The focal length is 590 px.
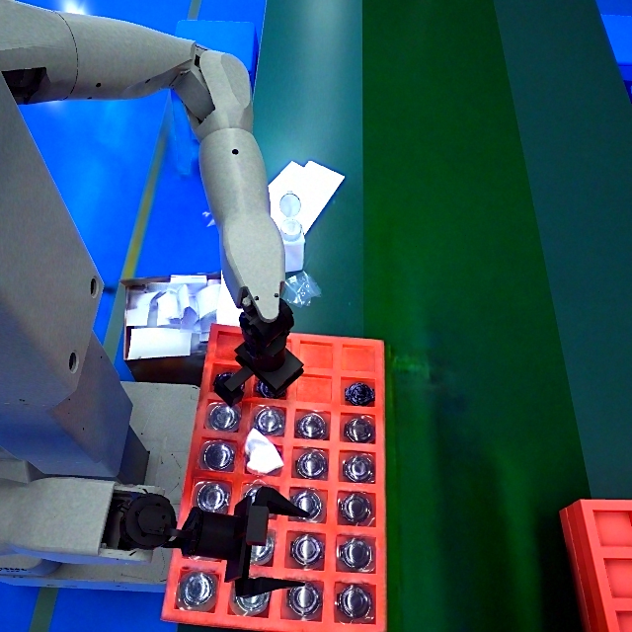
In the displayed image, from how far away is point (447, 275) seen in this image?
1278 millimetres

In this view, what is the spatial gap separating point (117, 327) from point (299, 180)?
3.033 feet

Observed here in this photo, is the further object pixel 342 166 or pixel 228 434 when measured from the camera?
pixel 342 166

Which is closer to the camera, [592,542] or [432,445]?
[592,542]

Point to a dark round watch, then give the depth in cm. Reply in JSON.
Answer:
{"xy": [363, 392], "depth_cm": 110.4}

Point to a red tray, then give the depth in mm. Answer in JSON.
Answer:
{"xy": [354, 361], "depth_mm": 1151}

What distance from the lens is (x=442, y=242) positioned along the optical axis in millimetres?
1323

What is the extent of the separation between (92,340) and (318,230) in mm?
547

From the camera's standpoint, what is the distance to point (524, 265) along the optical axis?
4.262 ft

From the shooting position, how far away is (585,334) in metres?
1.22

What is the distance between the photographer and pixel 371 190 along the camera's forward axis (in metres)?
1.40

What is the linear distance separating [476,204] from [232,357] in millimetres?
677

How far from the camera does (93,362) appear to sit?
1035mm

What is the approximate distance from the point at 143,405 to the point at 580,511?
42.84 inches

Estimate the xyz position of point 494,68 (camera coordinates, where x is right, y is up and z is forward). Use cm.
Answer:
(49.3, 68.4, 164.0)

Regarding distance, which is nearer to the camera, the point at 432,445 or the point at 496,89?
the point at 432,445

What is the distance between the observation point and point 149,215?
2225 millimetres

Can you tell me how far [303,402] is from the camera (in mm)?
1087

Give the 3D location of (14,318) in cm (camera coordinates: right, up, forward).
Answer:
(-32.4, -0.3, 63.7)
